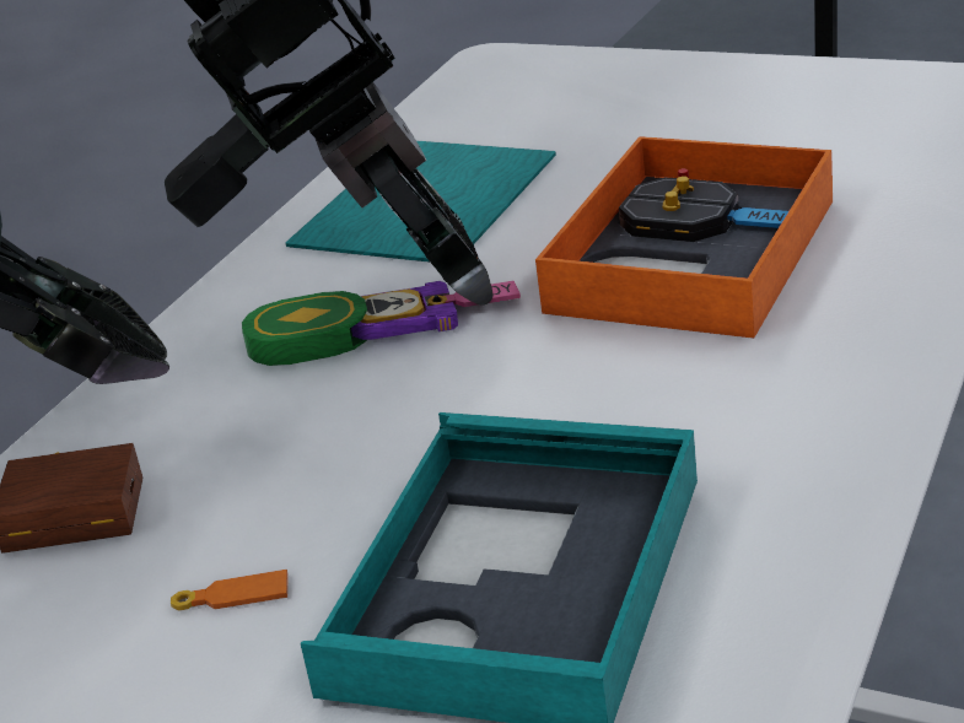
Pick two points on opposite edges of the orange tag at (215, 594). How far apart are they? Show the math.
Physical span ≈ 6.7 cm
Edges: (170, 602), (288, 583)
Apparent span = √((288 − 170)² + (602 − 583)²) = 120 px
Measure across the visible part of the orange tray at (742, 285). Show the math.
Physical span ≈ 17.7 cm
Edges: (569, 218), (806, 246)
Apparent span = √((806 − 569)² + (246 − 218)²) = 239 px
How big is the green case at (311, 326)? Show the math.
Physical span ≈ 8.6 cm
Edges: (244, 340), (363, 317)
Apparent span = √((363 − 244)² + (340 − 317)²) = 121 px
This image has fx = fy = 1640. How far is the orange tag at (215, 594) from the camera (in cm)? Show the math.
Distance = focal length × physical span / apparent span = 1640 × 6.7 / 120 = 91.6 cm
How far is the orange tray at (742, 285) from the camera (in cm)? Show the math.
Distance = focal length × physical span / apparent span = 1640 × 17.7 / 239 = 121.5 cm
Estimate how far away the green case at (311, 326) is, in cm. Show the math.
Distance = focal length × physical span / apparent span = 1640 × 8.6 / 121 = 116.6 cm
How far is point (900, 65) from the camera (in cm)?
152.7
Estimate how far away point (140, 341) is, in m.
1.031
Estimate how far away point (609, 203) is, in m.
1.282
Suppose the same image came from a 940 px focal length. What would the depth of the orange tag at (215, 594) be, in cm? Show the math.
Distance = focal length × physical span / apparent span = 940 × 6.7 / 120 = 52.5 cm
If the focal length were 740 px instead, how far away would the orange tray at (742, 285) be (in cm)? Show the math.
Distance = focal length × physical span / apparent span = 740 × 17.7 / 239 = 54.8 cm
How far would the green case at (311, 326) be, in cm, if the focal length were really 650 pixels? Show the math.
Distance = focal length × physical span / apparent span = 650 × 8.6 / 121 = 46.2 cm
